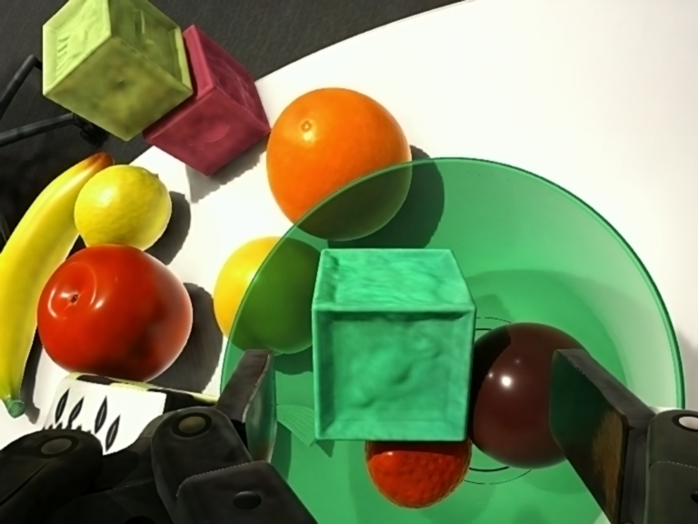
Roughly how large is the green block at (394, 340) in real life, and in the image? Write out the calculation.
Actual size ≈ 7.4 cm
Edge pixels: (394, 248), (394, 441)
Apparent size = 441 - 248 = 193 px
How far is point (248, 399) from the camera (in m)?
0.107
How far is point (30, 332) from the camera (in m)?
0.405
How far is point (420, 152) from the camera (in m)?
0.305
